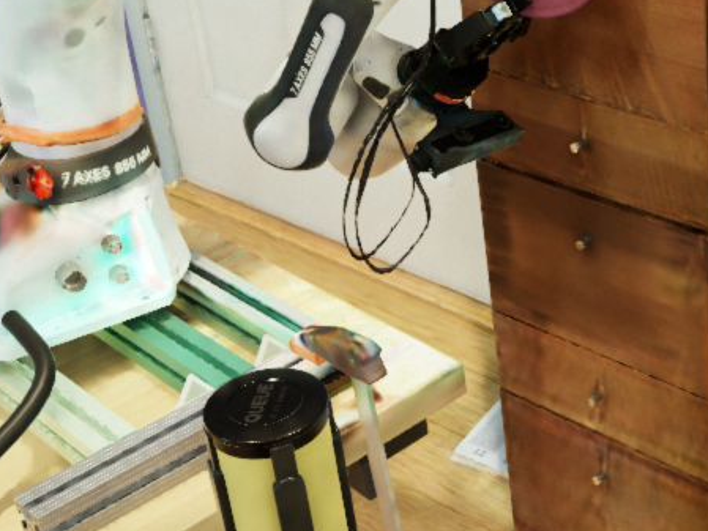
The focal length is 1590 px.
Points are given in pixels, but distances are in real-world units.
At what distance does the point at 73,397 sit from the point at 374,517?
1096mm

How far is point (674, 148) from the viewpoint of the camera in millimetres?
1689

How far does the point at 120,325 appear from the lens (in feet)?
4.623

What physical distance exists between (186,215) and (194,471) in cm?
199.3

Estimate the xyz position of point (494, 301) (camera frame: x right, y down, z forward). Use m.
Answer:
(0.180, 0.047, 2.045)

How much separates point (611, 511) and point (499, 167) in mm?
487

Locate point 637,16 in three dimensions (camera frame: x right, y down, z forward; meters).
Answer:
(0.297, -0.261, 1.641)

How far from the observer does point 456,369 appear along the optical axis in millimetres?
1341

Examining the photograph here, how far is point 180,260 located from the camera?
1.433 metres

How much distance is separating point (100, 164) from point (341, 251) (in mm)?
1648

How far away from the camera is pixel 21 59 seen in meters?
1.295

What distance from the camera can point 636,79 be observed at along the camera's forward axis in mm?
1684

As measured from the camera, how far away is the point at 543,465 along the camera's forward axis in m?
2.125

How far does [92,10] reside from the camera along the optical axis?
49.66 inches
